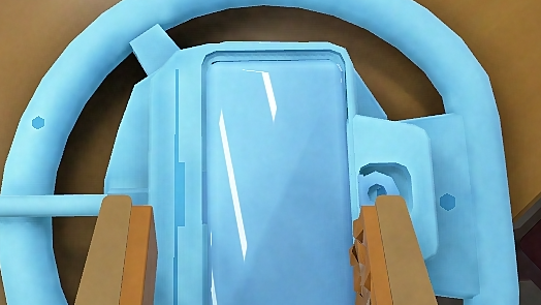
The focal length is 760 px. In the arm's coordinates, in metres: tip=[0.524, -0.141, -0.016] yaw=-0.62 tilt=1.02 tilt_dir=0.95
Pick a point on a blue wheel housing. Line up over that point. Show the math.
Blue wheel housing: pixel (450, 210)
Going straight down, the gripper lands at: (251, 236)
Gap right in the picture ≈ 0.039 m
Gap up in the picture ≈ 0.006 m
Picture right, in the arm's axes = (cos(yaw), sin(yaw)) = (cos(-0.62), sin(-0.62)) = (0.814, -0.581)
Picture up, in the arm's axes = (-sin(yaw), cos(yaw)) = (0.581, 0.814)
Move = gap right · picture right + gap up · picture up = 0.039 · (0.814, -0.581) + 0.006 · (0.581, 0.814) = (0.035, -0.018) m
New position = tip + move = (0.524, -0.141) + (0.035, -0.018) = (0.559, -0.159) m
Distance to move = √(0.035² + (-0.018)²) = 0.039 m
Lined up before moving (within 0.02 m)? 0.039 ≥ 0.02, so no
